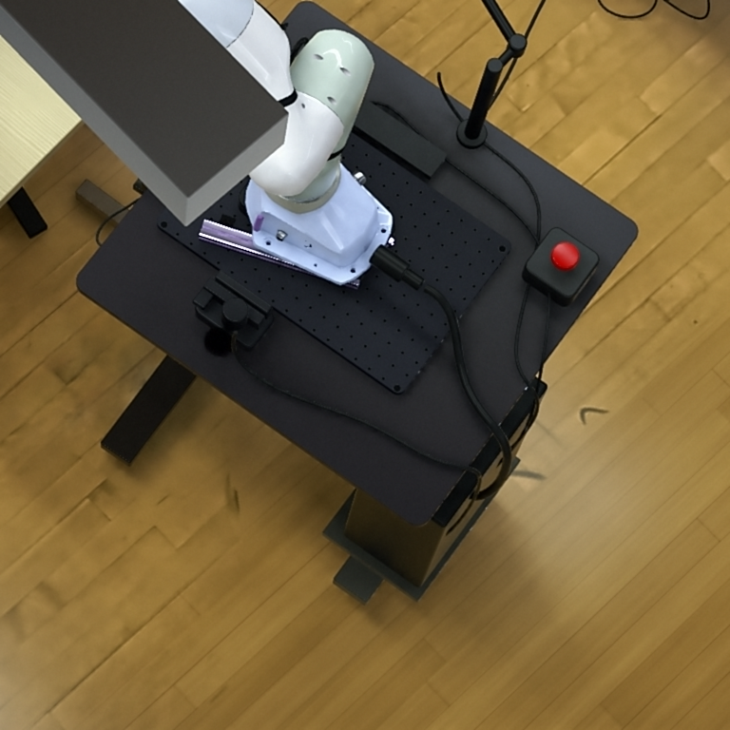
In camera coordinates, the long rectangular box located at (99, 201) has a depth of 16.9 feet.
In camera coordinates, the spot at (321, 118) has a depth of 13.1 feet.
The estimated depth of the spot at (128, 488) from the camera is 16.5 feet.
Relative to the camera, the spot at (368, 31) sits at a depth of 17.5 feet.
